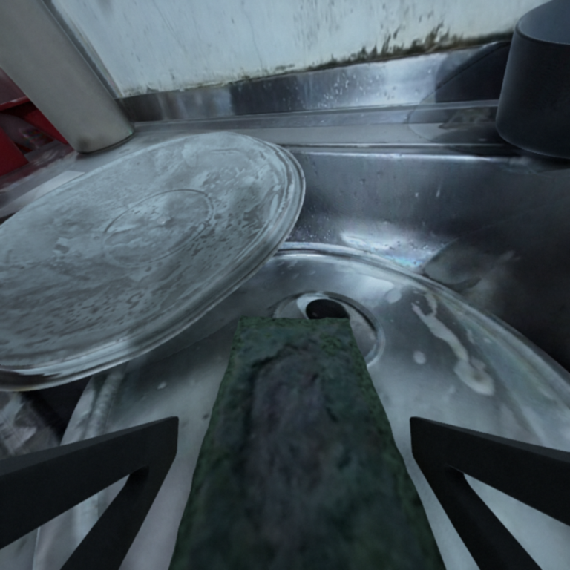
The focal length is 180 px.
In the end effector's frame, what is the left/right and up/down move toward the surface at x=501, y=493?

8.5cm to the right, 2.7cm down

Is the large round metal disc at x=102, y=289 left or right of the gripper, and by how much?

15.7cm to the left

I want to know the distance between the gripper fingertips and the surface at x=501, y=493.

9.0cm

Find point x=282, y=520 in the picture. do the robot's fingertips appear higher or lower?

higher

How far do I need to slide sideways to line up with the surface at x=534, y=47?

14.6cm to the right

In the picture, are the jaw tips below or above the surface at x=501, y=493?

above

